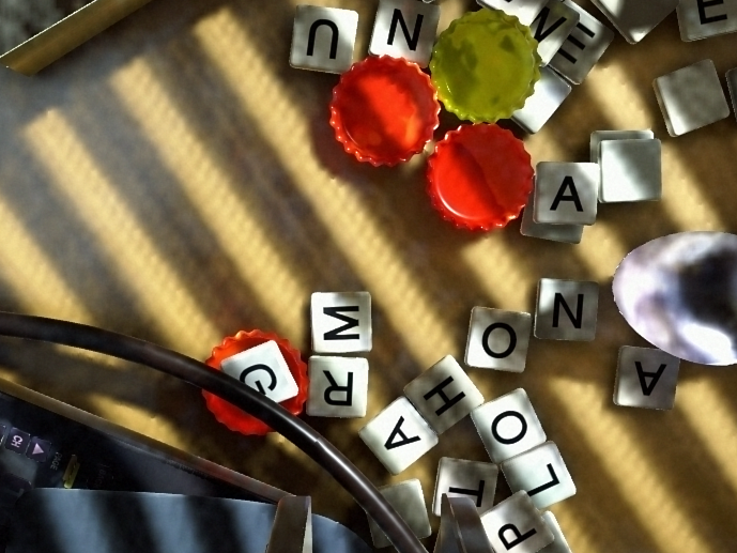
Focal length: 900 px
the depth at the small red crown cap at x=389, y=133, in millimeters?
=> That's 277 millimeters.
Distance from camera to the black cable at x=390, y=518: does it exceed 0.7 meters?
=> no
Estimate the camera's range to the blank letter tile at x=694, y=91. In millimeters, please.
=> The blank letter tile at x=694, y=91 sits about 276 millimeters away.
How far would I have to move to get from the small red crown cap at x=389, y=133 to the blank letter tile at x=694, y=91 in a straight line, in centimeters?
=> Approximately 9.3 centimeters.
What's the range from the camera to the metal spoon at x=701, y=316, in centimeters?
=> Its depth is about 28.3 centimeters.
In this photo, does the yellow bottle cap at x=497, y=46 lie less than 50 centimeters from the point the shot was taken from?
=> yes
